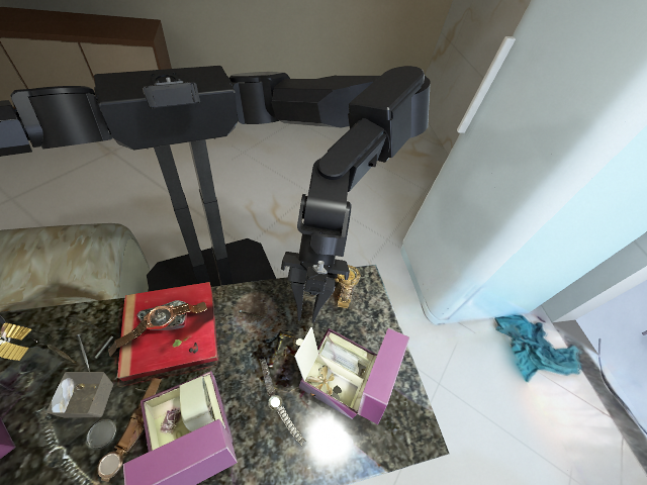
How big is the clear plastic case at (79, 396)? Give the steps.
Actual size ≈ 6.8 cm
Edges: (79, 371), (79, 417)
Size in pixels = 417 − 371 = 46 px
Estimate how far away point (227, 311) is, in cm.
66.2
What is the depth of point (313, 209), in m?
0.46
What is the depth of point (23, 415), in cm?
51.2
